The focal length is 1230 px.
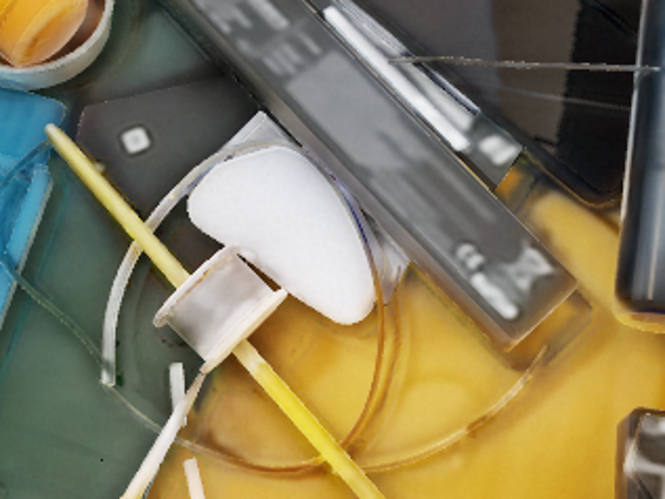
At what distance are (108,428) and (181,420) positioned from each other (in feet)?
0.094

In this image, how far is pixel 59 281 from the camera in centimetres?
43.5

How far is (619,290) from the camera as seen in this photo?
0.411m

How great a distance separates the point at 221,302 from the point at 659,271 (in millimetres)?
145

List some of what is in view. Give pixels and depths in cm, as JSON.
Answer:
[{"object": "dark grey laptop battery", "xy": [437, 156], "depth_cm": 43.3}, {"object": "yellow pencil", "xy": [265, 372], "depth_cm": 42.4}]

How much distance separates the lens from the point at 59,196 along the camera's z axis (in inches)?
17.48

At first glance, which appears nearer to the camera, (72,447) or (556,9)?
(72,447)

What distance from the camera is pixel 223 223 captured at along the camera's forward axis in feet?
1.428

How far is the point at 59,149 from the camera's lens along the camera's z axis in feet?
1.400

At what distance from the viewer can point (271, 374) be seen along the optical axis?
1.392 feet

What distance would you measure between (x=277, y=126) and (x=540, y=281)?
115 mm

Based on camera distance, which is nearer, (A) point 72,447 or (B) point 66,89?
(A) point 72,447

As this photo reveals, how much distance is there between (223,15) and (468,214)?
112mm

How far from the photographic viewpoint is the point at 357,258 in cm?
43.8

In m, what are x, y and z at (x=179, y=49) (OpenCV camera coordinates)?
(-0.059, -0.077, 0.468)

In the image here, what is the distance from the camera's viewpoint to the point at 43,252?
437 mm

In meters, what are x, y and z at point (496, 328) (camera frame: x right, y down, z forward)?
(0.056, 0.027, 0.422)

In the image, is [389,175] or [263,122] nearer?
[389,175]
